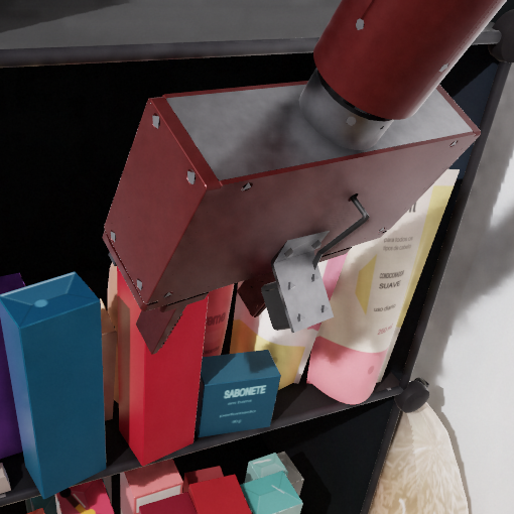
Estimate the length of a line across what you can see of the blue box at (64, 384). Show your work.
True size ~ 6.7 cm
Endpoints: (13, 393), (102, 378)
Size in pixels = sqrt((102 - 13)**2 + (393 - 378)**2) = 90 px
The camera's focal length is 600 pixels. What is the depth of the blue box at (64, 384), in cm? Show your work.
Depth = focal length * true size / size in pixels = 600 * 6.7 / 90 = 44.7 cm
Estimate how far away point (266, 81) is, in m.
0.67
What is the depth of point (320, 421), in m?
0.78
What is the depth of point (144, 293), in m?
0.26
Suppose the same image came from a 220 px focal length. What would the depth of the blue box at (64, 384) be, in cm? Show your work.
Depth = focal length * true size / size in pixels = 220 * 6.7 / 90 = 16.4 cm
